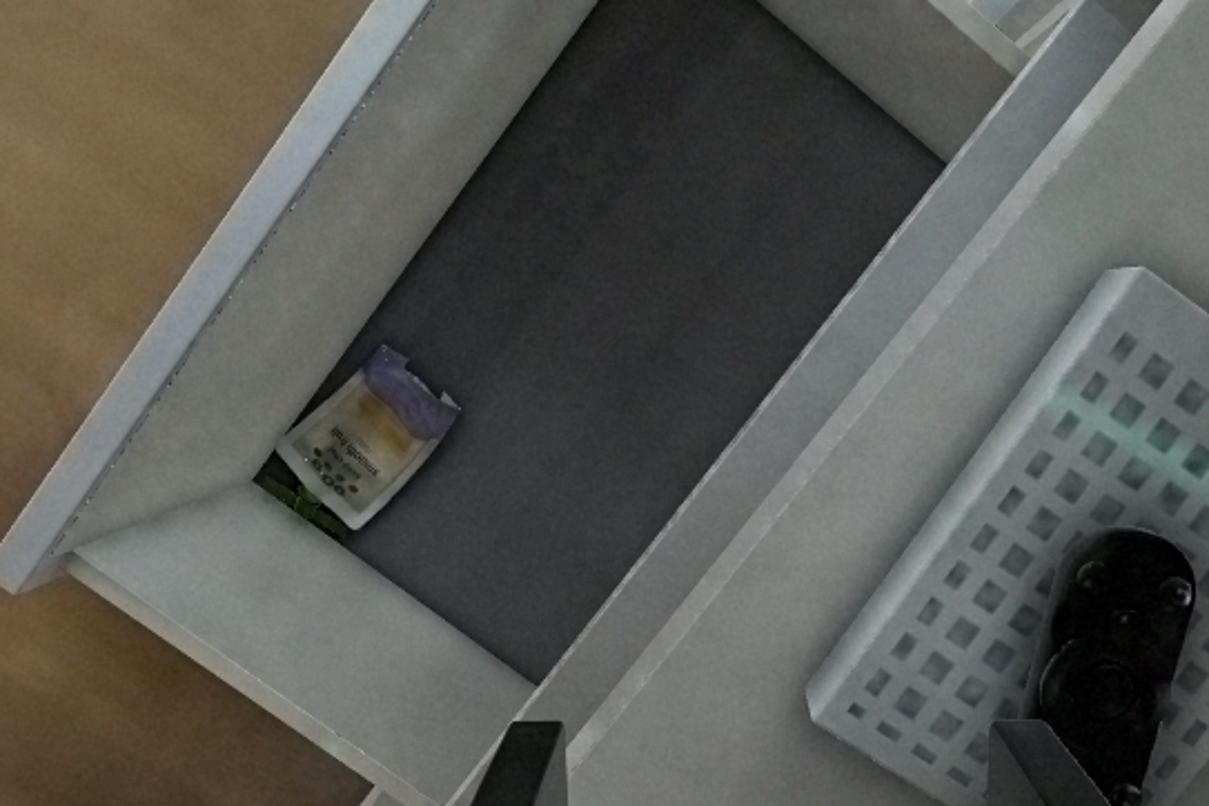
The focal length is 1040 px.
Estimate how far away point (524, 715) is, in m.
0.482
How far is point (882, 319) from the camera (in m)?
0.452
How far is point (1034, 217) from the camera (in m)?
0.249
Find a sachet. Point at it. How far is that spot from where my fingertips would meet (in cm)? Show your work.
Where the fingertips would meet: pixel (777, 773), depth ≈ 14.7 cm
Sachet: pixel (388, 417), depth ≈ 70.4 cm
Ahead = object depth - fingertip depth = 70.4 - 14.7 = 55.7 cm
Right of the fingertips ≈ -23.7 cm
Down from the fingertips ≈ -9.5 cm
Total distance = sqrt(ahead^2 + right^2 + down^2) = sqrt(55.7^2 + (-23.7)^2 + (-9.5)^2) = 61.3 cm
